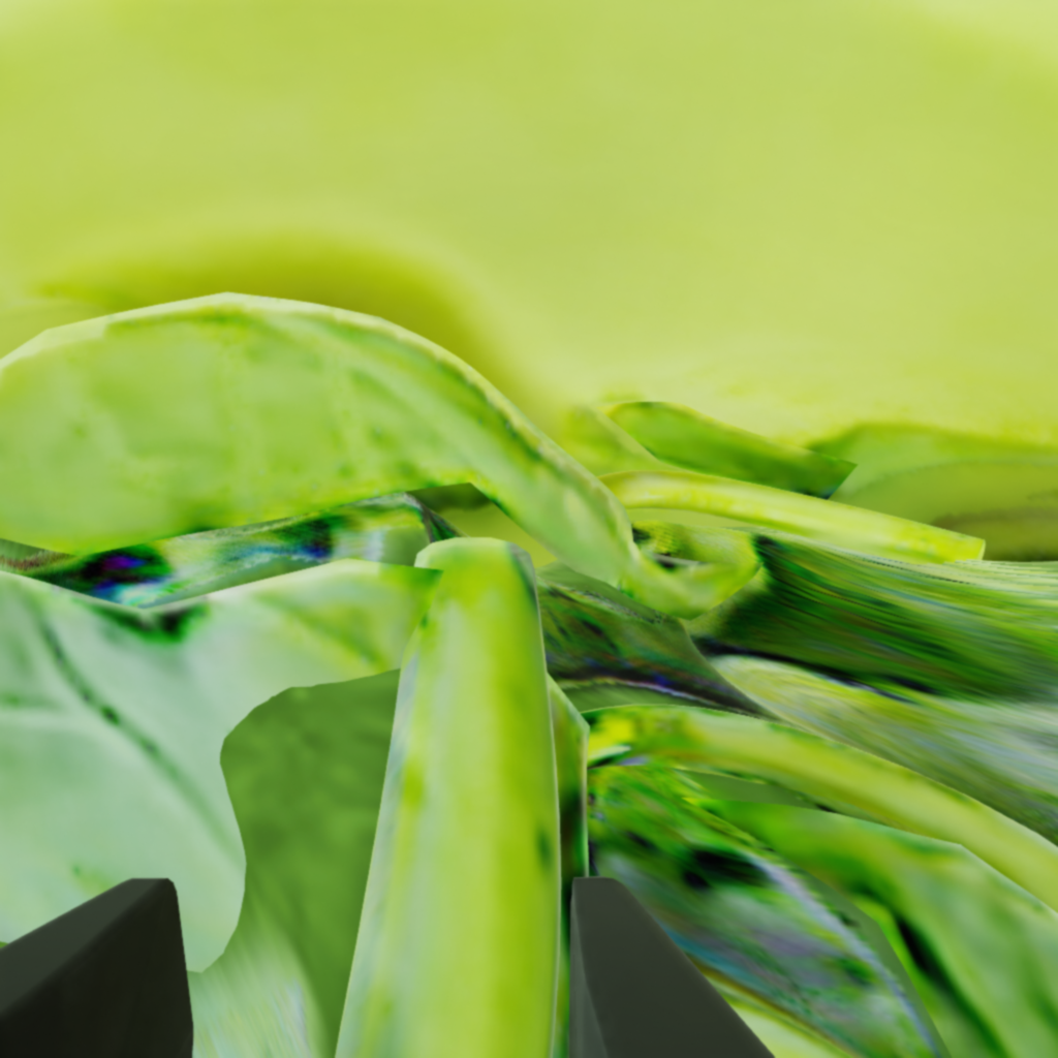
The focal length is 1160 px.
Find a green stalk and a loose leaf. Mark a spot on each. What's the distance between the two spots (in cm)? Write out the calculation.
Green stalk: pixel (415, 975), depth ≈ 8.4 cm
Loose leaf: pixel (292, 436), depth ≈ 12.7 cm
Offset across the image ≈ 4.6 cm
Depth offset = 12.7 - 8.4 = 4.3 cm
Total distance = sqrt(offset across the image^2 + depth offset^2) = sqrt(4.6^2 + 4.3^2) = 6.3 cm
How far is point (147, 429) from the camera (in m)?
0.13
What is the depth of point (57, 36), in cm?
14.4
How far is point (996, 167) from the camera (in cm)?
15.1
